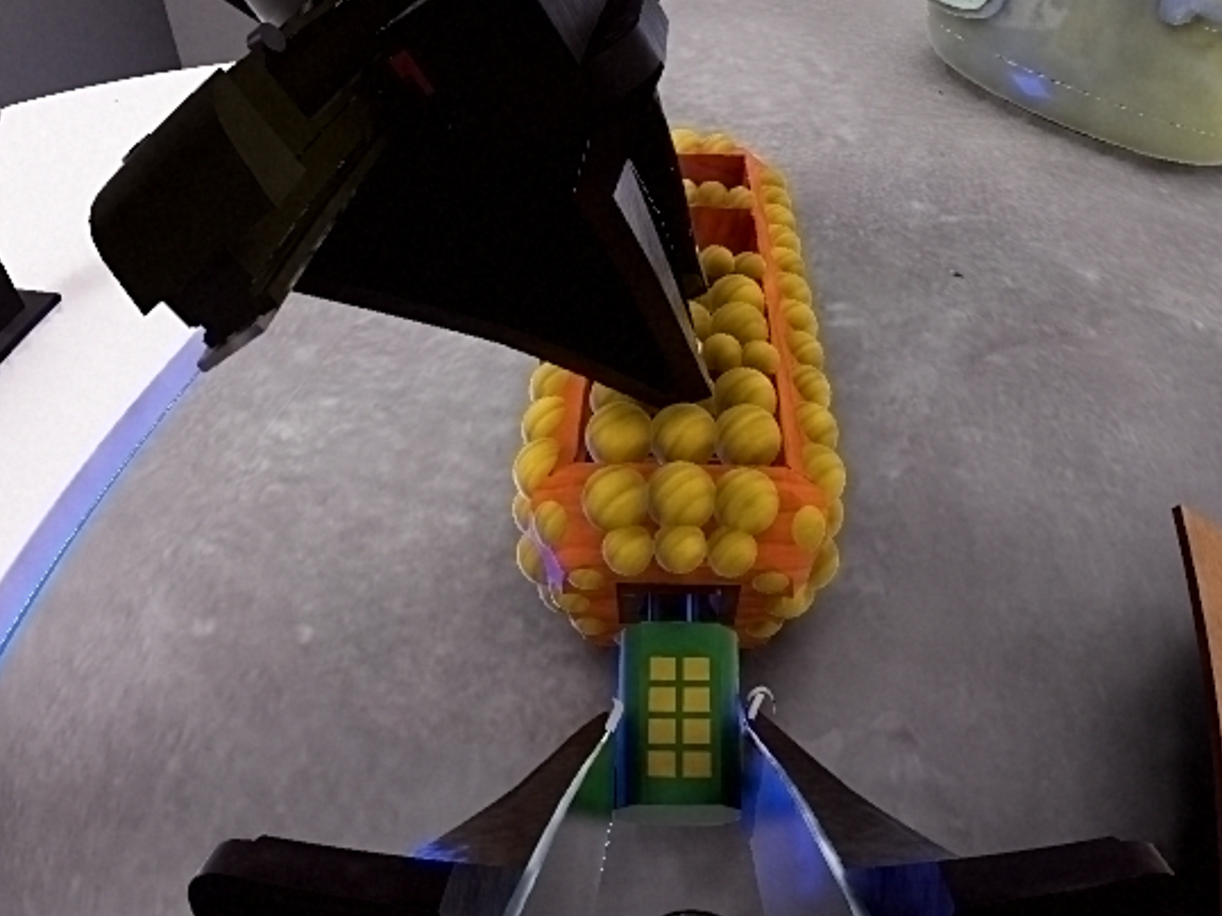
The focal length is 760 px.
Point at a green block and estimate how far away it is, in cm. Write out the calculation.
Location: (679, 713)
Opposite edges: (677, 621), (677, 825)
Apparent size = 825 - 621 = 204 px
Actual size ≈ 3.7 cm
Distance from the camera = focal length × actual size / apparent size = 760 × 3.7 / 204 = 13.8 cm
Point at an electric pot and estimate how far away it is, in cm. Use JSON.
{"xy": [1143, 71], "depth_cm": 31.4}
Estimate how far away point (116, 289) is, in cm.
27.4
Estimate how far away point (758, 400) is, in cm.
15.0
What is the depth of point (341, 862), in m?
0.056
